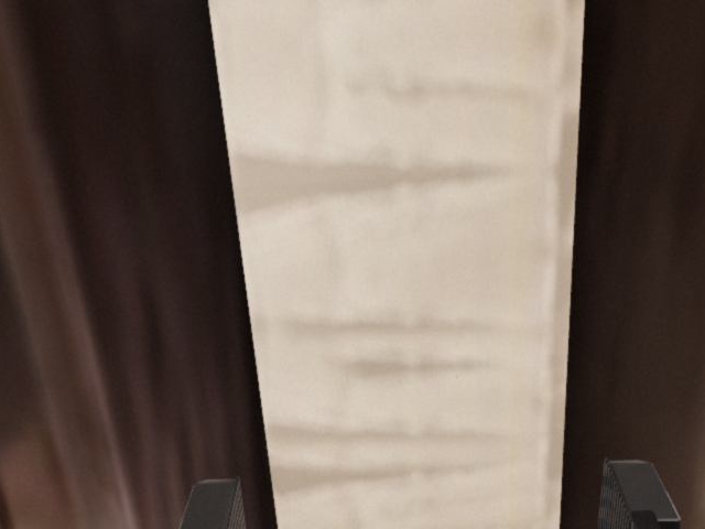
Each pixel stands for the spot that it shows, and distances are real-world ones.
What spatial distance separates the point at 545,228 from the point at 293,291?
5.1cm

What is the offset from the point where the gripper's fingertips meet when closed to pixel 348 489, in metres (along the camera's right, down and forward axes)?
(-0.015, 0.004, 0.018)

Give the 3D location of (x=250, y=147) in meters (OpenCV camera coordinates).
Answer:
(-0.019, -0.021, 0.157)

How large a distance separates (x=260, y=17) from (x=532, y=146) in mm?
54

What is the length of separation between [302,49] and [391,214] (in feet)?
0.114

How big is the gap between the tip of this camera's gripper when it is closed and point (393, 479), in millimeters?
17

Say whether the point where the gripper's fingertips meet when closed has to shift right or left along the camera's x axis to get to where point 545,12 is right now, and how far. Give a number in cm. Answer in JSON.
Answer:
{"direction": "right", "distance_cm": 1.9}

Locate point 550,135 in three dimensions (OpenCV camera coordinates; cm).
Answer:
(3.6, -2.4, 15.5)

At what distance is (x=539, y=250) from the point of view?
0.165 m

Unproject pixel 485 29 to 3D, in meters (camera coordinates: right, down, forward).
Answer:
(0.023, -0.041, 0.147)

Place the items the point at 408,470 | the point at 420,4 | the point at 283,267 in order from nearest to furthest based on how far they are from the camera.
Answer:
the point at 420,4, the point at 283,267, the point at 408,470

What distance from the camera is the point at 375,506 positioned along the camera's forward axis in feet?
0.630

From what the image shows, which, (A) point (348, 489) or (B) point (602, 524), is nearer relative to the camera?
(B) point (602, 524)

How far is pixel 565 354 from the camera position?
174mm

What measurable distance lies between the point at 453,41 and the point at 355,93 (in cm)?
1.9

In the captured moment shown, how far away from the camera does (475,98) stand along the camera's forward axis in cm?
15.3

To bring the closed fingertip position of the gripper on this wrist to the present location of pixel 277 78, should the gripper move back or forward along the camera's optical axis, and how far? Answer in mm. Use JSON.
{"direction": "back", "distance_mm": 20}

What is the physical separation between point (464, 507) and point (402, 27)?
4.19 inches

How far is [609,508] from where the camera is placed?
16.2 cm

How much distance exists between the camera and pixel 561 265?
16.6cm

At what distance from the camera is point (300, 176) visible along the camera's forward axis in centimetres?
15.9

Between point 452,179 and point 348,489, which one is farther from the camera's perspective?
point 348,489

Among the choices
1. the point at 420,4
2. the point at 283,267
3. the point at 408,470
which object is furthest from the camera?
the point at 408,470

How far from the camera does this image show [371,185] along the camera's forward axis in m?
0.160

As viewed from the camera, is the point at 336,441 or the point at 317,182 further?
the point at 336,441

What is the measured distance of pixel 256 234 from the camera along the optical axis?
0.165 m

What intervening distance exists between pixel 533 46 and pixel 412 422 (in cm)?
8.1
